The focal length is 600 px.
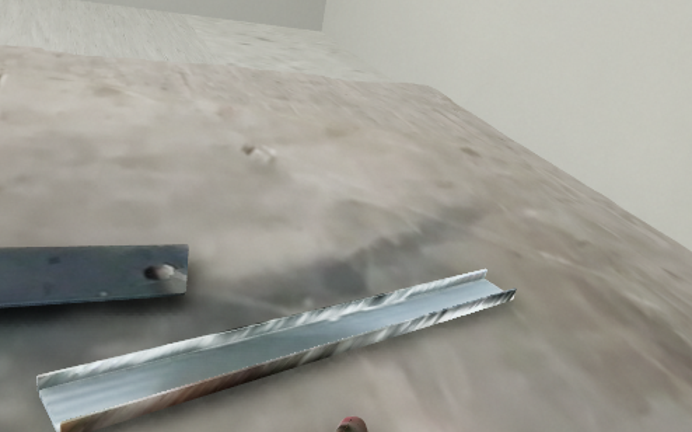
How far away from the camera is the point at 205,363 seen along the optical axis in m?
0.18

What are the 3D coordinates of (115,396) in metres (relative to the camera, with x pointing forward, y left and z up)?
(0.167, 0.061, -0.048)

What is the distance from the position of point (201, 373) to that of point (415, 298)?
0.09 meters

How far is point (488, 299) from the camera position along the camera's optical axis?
0.23 metres

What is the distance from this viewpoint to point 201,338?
18.6 centimetres

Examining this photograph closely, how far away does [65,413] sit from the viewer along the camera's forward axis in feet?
0.52

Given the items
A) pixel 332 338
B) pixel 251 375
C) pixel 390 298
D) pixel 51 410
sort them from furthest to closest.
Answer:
pixel 390 298
pixel 332 338
pixel 251 375
pixel 51 410

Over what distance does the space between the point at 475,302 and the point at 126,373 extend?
0.411ft

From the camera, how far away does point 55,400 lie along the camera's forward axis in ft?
0.53

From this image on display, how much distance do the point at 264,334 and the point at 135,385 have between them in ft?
0.14

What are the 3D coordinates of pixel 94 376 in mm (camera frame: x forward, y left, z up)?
(172, 68, -44)

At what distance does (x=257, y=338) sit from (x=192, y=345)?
21mm

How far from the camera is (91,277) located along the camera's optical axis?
204mm

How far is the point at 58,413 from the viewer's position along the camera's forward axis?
0.16 meters

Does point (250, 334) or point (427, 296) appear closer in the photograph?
point (250, 334)

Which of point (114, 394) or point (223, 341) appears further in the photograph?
point (223, 341)

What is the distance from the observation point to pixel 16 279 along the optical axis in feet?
0.65
